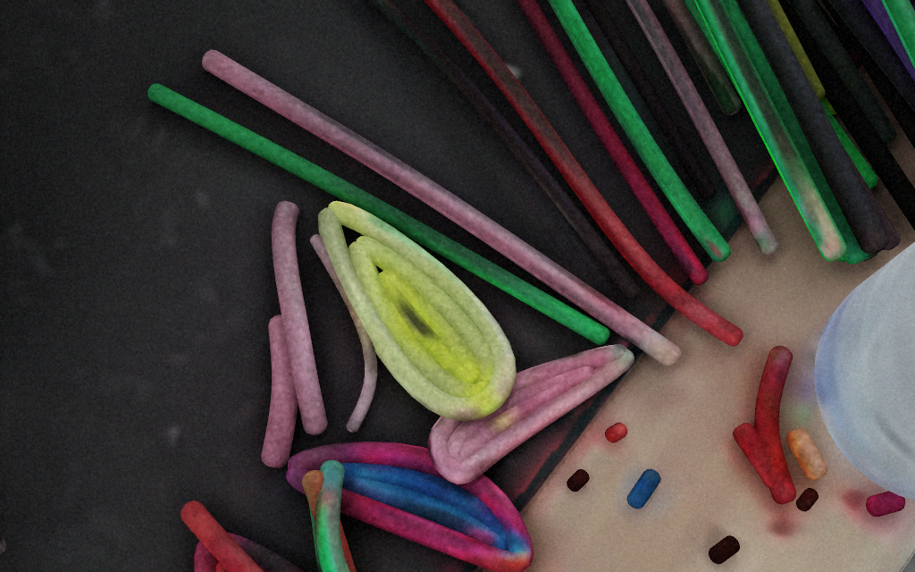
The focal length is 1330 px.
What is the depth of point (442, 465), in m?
0.322
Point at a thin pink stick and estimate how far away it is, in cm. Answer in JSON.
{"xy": [663, 349], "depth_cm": 34.1}
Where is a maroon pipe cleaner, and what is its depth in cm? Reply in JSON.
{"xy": [656, 216], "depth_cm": 35.3}
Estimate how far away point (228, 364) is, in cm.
33.8
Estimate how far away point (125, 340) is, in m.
0.337
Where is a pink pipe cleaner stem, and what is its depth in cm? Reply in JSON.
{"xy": [290, 287], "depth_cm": 33.4}
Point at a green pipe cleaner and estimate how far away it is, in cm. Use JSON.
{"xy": [621, 102], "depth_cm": 36.0}
